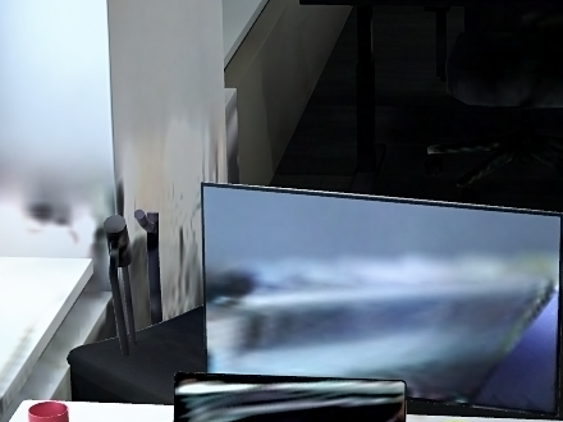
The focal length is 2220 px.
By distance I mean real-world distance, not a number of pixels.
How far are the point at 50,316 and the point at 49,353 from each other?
0.250ft

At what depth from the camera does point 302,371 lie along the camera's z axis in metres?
3.443

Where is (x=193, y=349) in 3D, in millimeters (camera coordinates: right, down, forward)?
(-178, 282, 4511)

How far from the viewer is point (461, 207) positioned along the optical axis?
10.836 ft

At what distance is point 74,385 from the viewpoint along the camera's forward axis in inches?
174.40

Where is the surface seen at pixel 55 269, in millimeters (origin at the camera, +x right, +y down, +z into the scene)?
(-486, 125, 4769)

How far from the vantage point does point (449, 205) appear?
10.847 feet

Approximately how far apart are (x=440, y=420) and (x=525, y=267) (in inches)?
16.54

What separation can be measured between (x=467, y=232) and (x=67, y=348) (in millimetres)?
1432

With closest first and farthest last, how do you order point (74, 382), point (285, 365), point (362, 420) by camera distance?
point (362, 420), point (285, 365), point (74, 382)

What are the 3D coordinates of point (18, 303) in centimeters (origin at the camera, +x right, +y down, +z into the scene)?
(-54.2, 19.1, 456.8)

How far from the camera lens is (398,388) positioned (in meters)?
3.191

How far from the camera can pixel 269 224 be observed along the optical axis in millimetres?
3386

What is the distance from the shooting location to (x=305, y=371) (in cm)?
344.2

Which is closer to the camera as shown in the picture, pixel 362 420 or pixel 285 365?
pixel 362 420

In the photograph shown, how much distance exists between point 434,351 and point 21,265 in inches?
64.16

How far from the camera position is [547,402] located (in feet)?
11.018

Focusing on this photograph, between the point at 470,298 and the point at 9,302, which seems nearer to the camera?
the point at 470,298

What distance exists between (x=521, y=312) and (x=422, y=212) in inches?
8.30

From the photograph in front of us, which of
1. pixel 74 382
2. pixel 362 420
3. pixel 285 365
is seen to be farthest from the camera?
pixel 74 382

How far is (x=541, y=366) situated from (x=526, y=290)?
0.121 metres

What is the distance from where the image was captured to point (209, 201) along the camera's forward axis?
339.9 centimetres

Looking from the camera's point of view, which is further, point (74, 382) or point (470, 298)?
point (74, 382)
